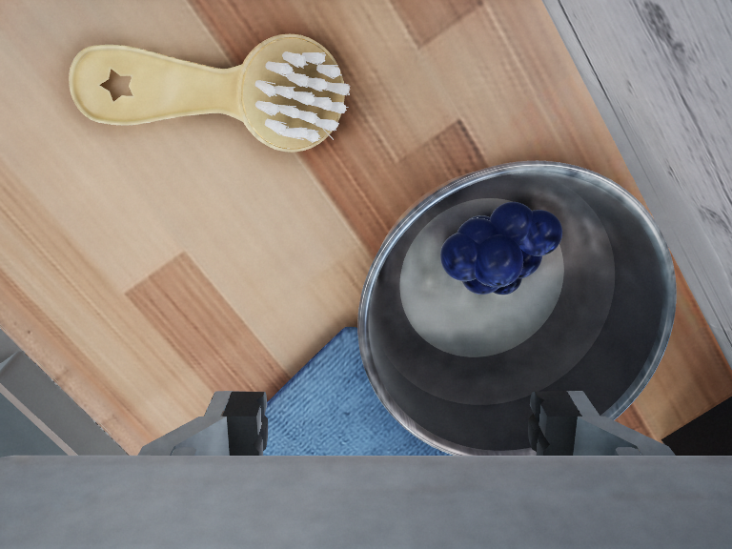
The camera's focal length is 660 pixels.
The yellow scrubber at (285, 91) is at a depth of 21.8cm.
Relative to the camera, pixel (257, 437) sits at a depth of 18.0cm.
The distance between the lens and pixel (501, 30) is 24.8cm.
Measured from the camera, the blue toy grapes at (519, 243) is 24.9cm away.
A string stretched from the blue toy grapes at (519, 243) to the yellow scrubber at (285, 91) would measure 10.3cm.
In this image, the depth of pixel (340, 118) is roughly 25.2cm.
